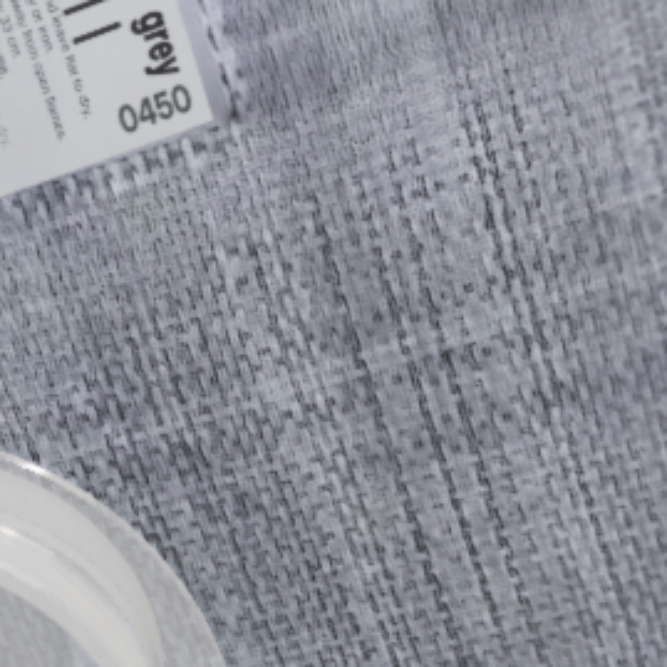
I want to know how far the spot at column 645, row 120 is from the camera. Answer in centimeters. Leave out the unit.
17.2

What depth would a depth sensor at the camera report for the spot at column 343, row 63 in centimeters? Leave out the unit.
17.0

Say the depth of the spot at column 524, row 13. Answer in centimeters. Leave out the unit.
16.9

